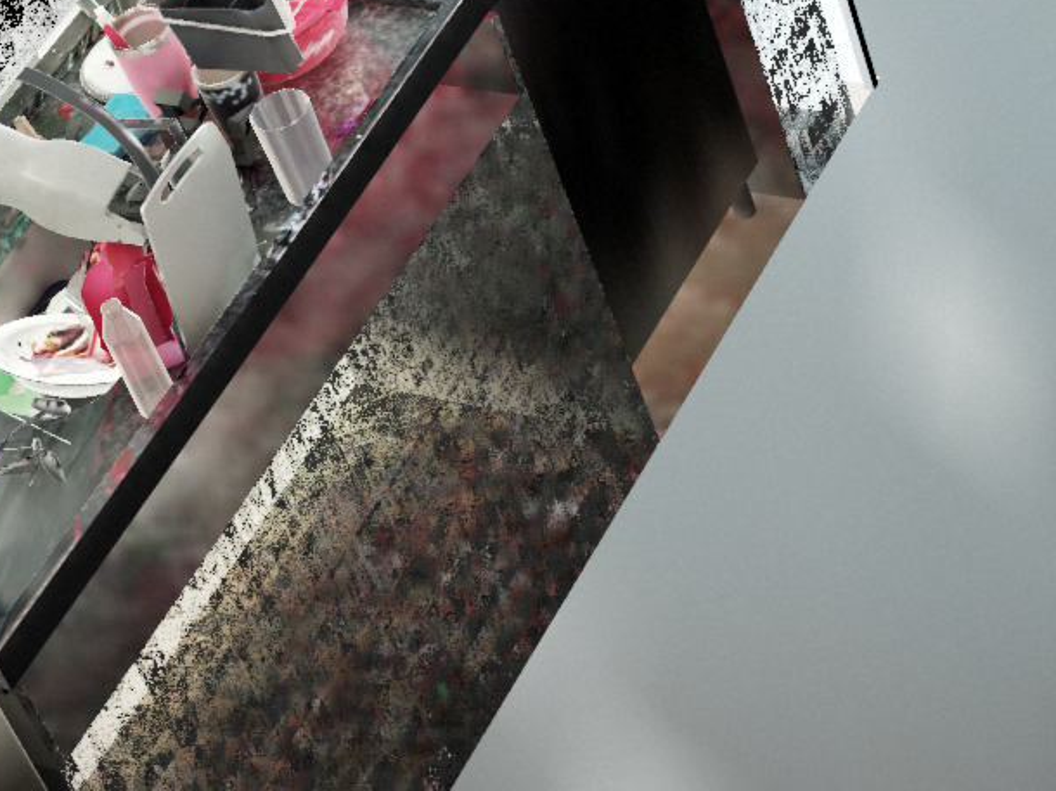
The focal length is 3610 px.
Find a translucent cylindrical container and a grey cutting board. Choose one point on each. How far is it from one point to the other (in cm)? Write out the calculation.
Translucent cylindrical container: pixel (276, 125), depth ~ 467.0 cm
Grey cutting board: pixel (198, 213), depth ~ 441.3 cm
Gap in the image plane ~ 13.9 cm
Depth gap = 467.0 - 441.3 = 25.7 cm
Straight-line distance = sqrt(gap in the image plane**2 + depth gap**2) = sqrt(13.9**2 + 25.7**2) = 29.2 cm
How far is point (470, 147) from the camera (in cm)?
492.3
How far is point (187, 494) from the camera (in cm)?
458.0
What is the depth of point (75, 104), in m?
4.43
